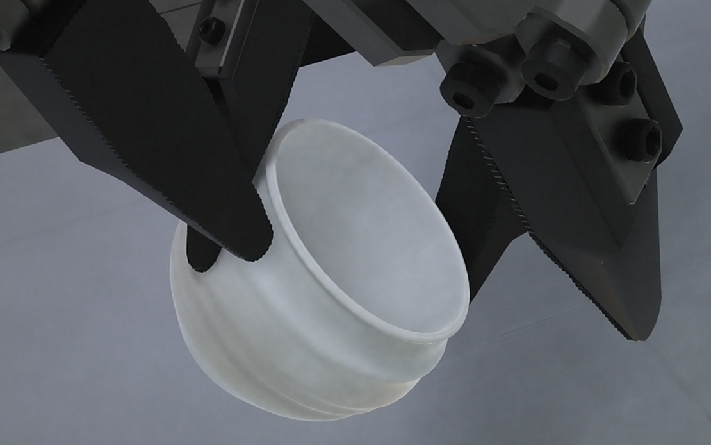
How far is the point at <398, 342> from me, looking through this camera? 29.9 cm
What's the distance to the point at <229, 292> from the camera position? 29.6 cm
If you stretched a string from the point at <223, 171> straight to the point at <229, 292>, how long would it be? 4.2 cm
